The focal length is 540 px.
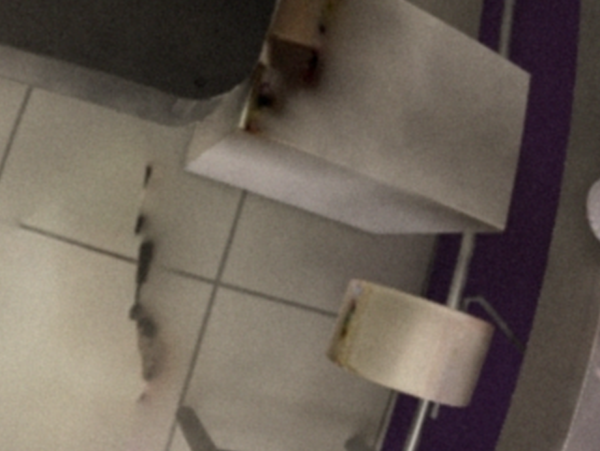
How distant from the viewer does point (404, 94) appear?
679mm

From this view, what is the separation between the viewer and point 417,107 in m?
0.685

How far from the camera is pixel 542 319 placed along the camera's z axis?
215mm

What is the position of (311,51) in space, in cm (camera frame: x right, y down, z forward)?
(1.5, -20.9, 63.2)

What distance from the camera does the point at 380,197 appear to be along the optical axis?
0.753 m

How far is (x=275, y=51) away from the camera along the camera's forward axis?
2.019 feet

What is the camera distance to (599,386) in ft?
0.613

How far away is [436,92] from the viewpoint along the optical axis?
0.698 meters

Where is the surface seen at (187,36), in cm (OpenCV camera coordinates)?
(-11.9, -20.7, 55.8)

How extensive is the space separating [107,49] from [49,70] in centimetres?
16.5

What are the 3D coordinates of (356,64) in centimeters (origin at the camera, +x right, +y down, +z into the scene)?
(7.1, -19.9, 65.4)

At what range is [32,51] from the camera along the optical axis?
49.7 centimetres

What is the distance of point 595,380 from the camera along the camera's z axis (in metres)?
0.186
